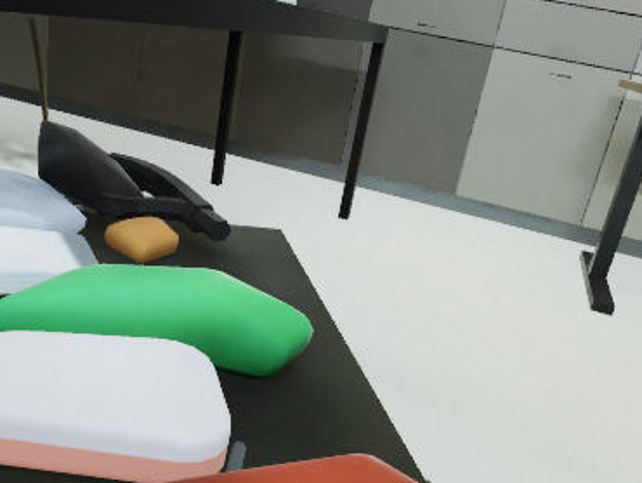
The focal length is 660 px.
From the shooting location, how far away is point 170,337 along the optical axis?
0.17 m

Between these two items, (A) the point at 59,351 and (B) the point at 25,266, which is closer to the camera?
(A) the point at 59,351

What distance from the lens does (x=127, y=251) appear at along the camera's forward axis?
0.755 feet

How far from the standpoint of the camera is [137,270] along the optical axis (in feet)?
0.58

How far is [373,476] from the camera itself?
0.13m

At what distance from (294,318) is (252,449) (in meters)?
0.04

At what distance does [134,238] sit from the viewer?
0.753 feet

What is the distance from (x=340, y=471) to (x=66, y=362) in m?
0.06

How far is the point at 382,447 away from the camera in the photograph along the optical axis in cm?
15.3

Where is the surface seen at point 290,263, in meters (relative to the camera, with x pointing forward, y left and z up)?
(0.257, 0.012, -0.009)

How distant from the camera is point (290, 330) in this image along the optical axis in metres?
0.17

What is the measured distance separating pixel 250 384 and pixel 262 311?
0.02 m

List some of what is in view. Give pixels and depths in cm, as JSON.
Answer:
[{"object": "white rounded slab", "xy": [155, 384], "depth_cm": 13.8}]

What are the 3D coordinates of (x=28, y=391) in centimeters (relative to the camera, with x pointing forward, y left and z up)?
(12.6, 5.7, -2.9)

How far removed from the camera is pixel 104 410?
4.95 inches

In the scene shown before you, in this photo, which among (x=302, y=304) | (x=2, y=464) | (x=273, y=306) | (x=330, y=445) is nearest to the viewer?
(x=2, y=464)

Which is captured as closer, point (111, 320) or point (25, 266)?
point (111, 320)
